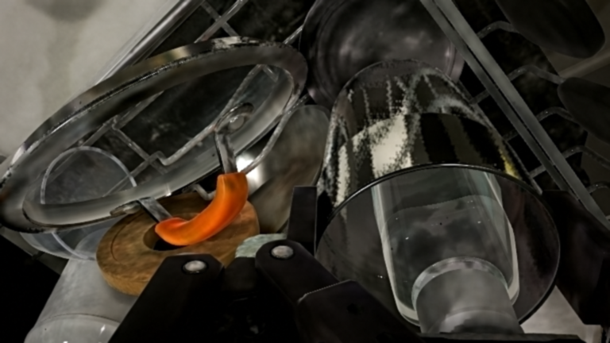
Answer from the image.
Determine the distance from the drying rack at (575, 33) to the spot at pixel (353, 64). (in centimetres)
11.2 cm
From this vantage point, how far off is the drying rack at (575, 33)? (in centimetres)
18.8 cm
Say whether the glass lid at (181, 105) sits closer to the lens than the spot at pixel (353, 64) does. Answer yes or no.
Yes
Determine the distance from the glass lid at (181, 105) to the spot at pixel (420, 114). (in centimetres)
9.5 cm
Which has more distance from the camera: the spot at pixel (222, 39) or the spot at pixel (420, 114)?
The spot at pixel (222, 39)
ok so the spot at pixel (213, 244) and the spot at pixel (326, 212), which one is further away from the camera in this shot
The spot at pixel (213, 244)
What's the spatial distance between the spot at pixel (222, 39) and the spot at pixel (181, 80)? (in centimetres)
2.8 cm
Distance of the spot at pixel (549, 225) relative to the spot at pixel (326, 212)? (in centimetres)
6.3 cm
